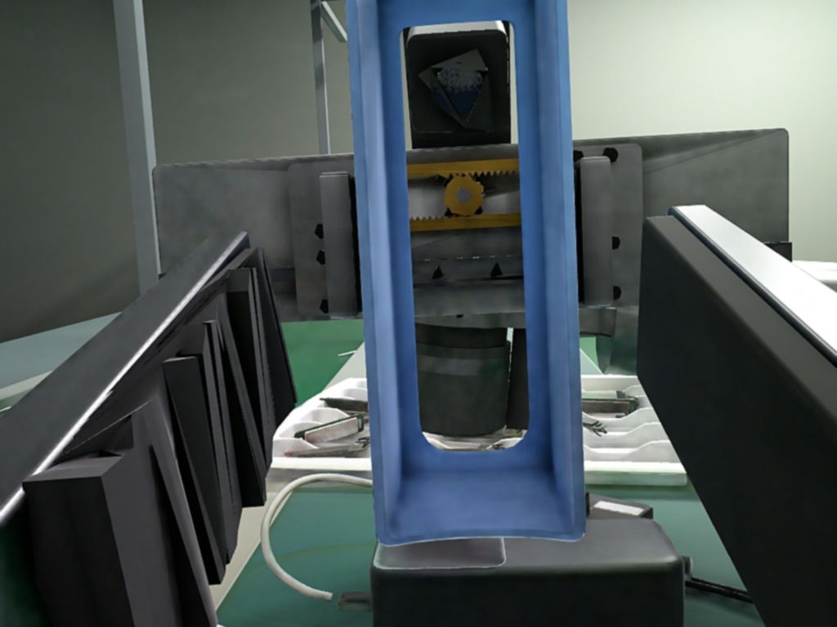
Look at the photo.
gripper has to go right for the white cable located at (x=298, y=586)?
no
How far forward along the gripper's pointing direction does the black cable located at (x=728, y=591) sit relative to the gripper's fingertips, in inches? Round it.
9 in in the pointing direction.
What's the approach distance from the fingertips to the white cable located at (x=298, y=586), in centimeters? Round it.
20 cm.
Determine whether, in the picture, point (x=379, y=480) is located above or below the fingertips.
In the picture, point (x=379, y=480) is below the fingertips.
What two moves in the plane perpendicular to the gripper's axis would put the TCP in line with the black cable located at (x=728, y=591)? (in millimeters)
Move the gripper 142 mm to the right and 238 mm down.
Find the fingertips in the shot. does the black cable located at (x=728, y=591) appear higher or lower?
The black cable located at (x=728, y=591) is lower in the shot.
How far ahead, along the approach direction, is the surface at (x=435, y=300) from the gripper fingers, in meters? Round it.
Still 0.11 m.
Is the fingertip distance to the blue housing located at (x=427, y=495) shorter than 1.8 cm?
no
